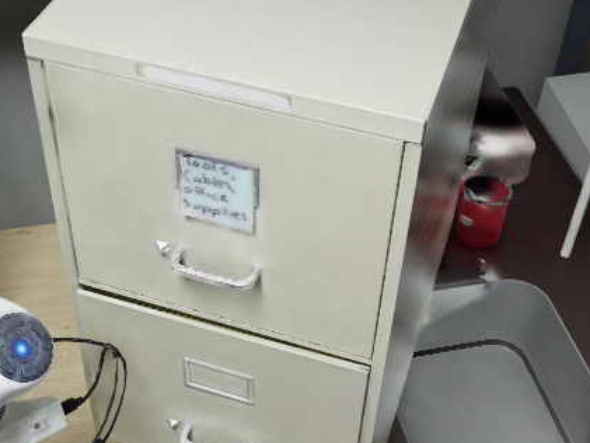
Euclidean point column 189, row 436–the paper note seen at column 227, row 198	17.2 inches
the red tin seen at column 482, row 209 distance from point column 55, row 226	30.6 inches
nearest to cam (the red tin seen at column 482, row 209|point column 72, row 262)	Point column 72, row 262
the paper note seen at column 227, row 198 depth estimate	37.7 inches
